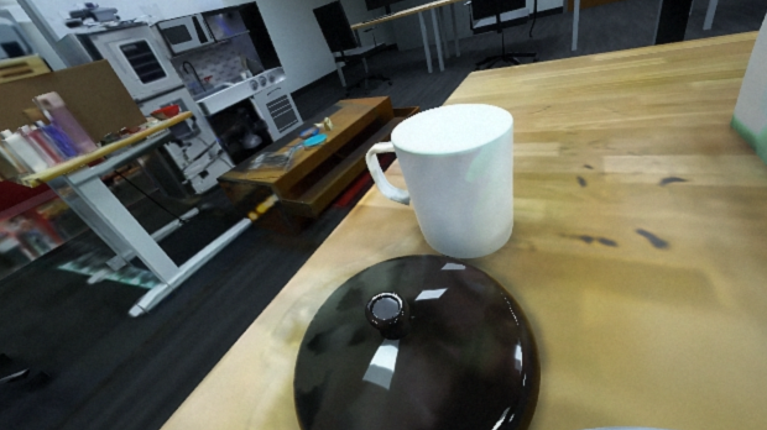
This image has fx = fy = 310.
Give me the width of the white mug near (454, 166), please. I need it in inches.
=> 3.7 in
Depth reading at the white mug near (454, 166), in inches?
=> 6.3 in
